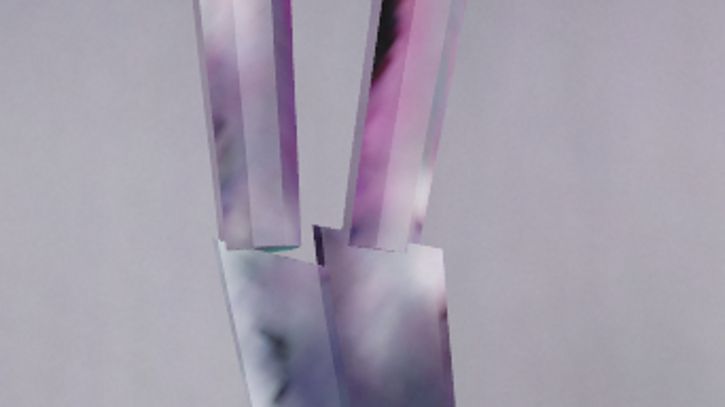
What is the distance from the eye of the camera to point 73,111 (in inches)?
6.30

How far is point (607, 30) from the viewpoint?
0.139 meters

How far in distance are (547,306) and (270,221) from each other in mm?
67

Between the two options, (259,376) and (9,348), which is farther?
(9,348)

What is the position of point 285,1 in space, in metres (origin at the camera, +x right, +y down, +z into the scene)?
(-0.006, -0.016, 0.080)

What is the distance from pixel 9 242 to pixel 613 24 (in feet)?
0.305

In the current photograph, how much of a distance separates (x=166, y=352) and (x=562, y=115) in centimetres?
6.4

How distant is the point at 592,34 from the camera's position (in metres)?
0.139

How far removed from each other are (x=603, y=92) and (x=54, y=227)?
0.082 meters

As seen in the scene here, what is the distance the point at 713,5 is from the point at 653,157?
2.2 centimetres

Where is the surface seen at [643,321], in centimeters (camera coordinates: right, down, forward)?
(3.6, 1.5, 13.0)

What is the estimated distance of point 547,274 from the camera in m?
0.135

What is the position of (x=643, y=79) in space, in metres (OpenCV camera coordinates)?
(0.038, -0.017, 0.137)

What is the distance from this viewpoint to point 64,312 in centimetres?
15.3

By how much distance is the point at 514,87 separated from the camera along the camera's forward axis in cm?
14.1

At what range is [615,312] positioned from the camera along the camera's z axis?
5.17 inches

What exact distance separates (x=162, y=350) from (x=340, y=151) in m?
0.037

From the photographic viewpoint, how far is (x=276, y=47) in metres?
0.078

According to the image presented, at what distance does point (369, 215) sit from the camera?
78mm
